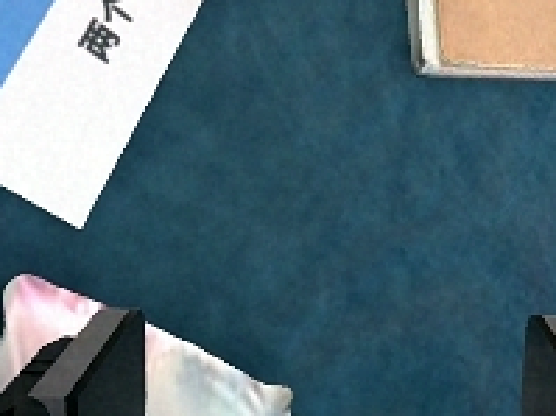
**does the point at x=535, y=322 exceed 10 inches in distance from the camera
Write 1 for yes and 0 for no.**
0

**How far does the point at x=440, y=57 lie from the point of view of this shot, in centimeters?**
~31.0 centimeters

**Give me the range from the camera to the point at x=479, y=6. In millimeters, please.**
~323 millimeters

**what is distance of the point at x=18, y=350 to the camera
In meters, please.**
~0.201 meters

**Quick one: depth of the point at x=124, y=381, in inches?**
~5.5 inches

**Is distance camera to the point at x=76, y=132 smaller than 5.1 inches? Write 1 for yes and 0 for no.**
0

